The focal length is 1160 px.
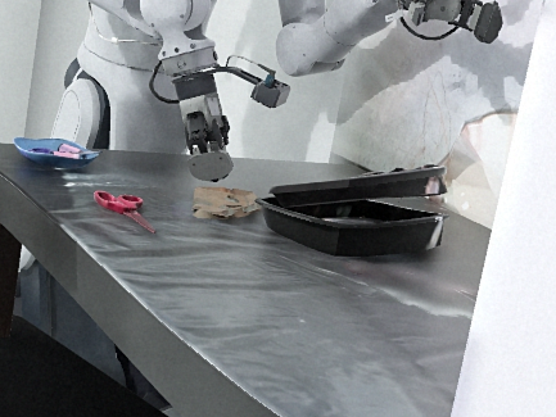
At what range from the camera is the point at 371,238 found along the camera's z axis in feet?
5.229

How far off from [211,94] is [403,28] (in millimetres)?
655

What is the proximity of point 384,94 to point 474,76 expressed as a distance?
0.252 meters

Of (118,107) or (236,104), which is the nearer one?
(118,107)

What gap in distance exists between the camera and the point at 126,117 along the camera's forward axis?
208.8 cm

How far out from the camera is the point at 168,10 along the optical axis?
5.108ft

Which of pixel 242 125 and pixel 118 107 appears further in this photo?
pixel 242 125

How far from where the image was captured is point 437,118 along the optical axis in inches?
81.05

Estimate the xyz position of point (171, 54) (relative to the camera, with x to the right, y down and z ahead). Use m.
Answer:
(-0.145, -0.211, 1.582)

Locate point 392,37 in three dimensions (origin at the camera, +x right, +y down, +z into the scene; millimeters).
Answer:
(213, -319, 2178)

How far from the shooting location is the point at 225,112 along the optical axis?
2.728 m

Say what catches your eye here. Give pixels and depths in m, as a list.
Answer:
- black container (337, 235): 1.563 m
- blue dish (41, 161): 1.779 m
- red scissors (116, 205): 1.604 m

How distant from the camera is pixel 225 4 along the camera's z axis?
108.08 inches

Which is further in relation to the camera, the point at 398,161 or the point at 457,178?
the point at 398,161

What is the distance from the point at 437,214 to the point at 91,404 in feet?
1.918

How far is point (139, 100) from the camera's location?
6.825ft

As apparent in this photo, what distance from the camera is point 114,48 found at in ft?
6.798

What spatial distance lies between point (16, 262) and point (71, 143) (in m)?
0.215
